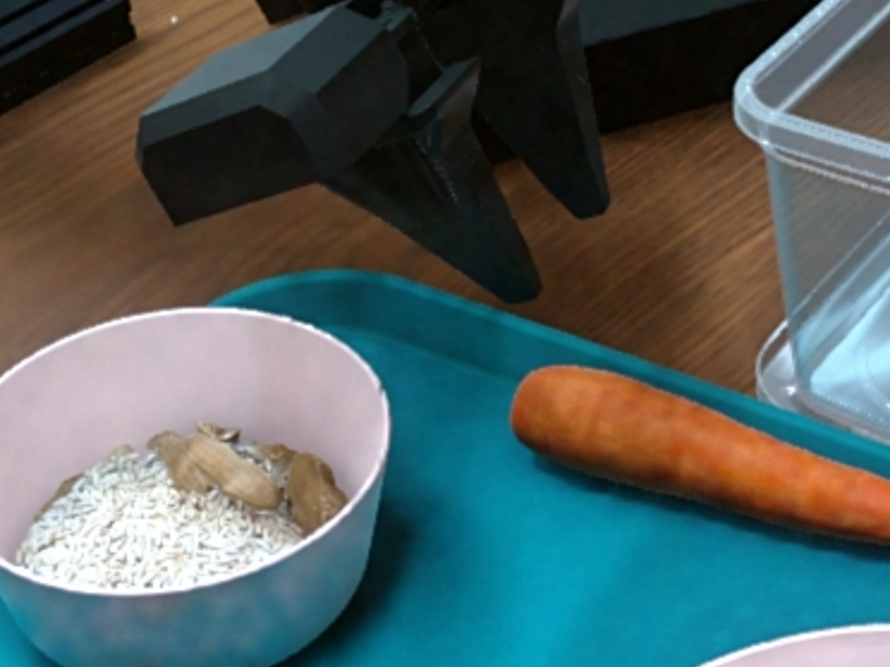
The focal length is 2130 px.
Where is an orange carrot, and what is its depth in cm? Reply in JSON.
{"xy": [745, 462], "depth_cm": 57.4}
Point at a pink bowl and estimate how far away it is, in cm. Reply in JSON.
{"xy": [44, 421], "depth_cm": 60.7}
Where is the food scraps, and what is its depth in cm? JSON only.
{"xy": [305, 488], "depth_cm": 59.9}
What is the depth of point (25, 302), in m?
0.726
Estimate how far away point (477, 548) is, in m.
0.587
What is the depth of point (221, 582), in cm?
51.5
